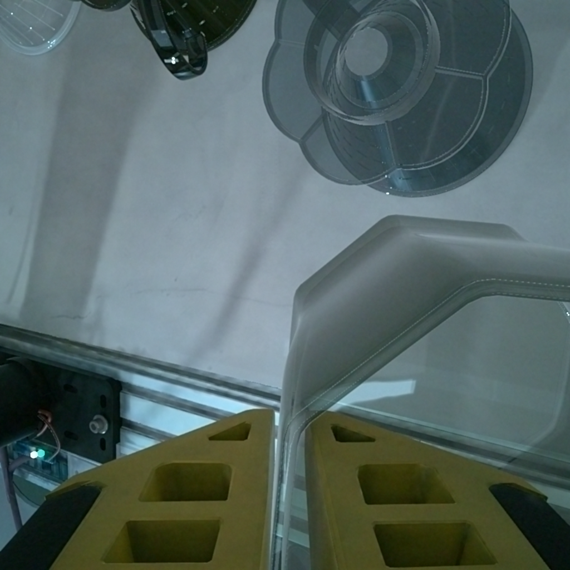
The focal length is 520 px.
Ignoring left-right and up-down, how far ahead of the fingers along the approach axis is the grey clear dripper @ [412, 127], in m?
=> About 0.133 meters.
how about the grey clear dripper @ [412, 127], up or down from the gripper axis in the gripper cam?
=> Head up to aim at the grey clear dripper @ [412, 127].
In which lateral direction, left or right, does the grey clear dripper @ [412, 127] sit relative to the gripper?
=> right
